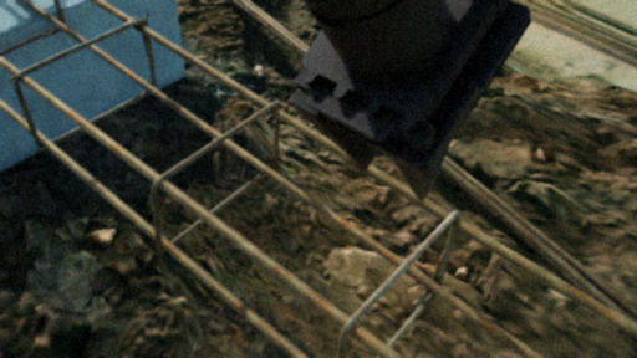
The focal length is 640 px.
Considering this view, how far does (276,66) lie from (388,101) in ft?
2.849

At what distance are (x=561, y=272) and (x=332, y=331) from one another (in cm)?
28.5

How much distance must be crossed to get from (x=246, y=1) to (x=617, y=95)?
2.205 feet

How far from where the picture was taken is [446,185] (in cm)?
88.9

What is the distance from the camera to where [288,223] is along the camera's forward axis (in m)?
0.820

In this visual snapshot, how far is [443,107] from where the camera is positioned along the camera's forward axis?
1.011 ft

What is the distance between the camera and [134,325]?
2.247 feet

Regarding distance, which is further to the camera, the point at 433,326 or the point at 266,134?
the point at 266,134

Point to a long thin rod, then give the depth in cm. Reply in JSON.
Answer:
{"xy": [499, 201], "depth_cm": 82.7}

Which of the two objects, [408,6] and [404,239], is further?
[404,239]

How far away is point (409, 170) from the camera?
0.321m

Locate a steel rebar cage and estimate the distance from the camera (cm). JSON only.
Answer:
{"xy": [169, 188], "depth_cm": 46.3}

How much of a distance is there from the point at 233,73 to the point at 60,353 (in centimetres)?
55.4

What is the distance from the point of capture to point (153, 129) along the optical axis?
37.57 inches

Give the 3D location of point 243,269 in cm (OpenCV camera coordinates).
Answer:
(-9.0, 10.8, 76.0)

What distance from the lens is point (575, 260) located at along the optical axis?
2.497ft

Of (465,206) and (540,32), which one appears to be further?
(540,32)

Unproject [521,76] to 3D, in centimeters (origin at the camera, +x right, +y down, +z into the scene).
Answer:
(35.6, -18.0, 111.3)

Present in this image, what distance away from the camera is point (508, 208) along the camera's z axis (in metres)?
0.819
